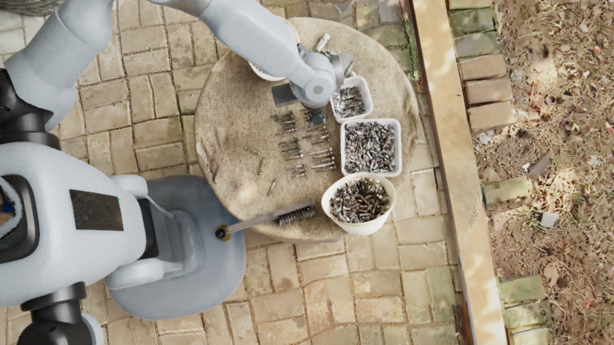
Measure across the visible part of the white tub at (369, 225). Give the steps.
Physical size ≈ 15.9 cm
Edge pixels: (340, 226), (380, 175)
Size in the image = √((380 - 340)² + (226 - 175)²) = 65 px
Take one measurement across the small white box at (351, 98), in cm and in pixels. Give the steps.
Physical size ≈ 10.0 cm
Edge pixels: (330, 104), (369, 94)
Size in the image = √((369 - 330)² + (104 - 94)²) = 40 px
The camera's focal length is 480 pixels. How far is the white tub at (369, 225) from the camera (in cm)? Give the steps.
Distance = focal length · physical size / size in the image = 480 · 15.9 / 65 = 117.4 cm
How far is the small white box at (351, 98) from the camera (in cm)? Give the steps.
Distance = focal length · physical size / size in the image = 480 · 10.0 / 40 = 120.0 cm
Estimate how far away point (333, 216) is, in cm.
118.1
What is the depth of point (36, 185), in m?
0.759
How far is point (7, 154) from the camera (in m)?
0.768
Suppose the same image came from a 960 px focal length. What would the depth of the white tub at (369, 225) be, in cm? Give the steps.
Distance = focal length · physical size / size in the image = 960 · 15.9 / 65 = 234.8 cm
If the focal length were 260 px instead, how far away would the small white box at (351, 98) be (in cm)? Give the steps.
Distance = focal length · physical size / size in the image = 260 · 10.0 / 40 = 65.0 cm
